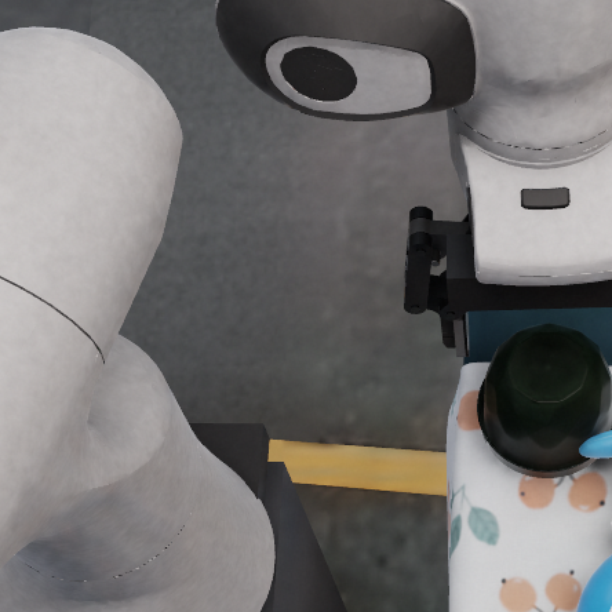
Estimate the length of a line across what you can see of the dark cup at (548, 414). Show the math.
Real span ≈ 8.8 cm
Opposite edges: (548, 322), (548, 470)
Span in pixels = 470 − 322 = 148 px
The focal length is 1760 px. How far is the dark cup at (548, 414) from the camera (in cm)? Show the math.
Distance from the camera = focal length × real span ÷ span in pixels = 1760 × 8.8 ÷ 148 = 104.6 cm
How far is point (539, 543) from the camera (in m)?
1.028
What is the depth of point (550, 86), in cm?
73.1
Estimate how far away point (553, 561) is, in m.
1.023
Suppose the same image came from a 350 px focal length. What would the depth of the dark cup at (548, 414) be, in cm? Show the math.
Distance from the camera = focal length × real span ÷ span in pixels = 350 × 8.8 ÷ 148 = 20.8 cm
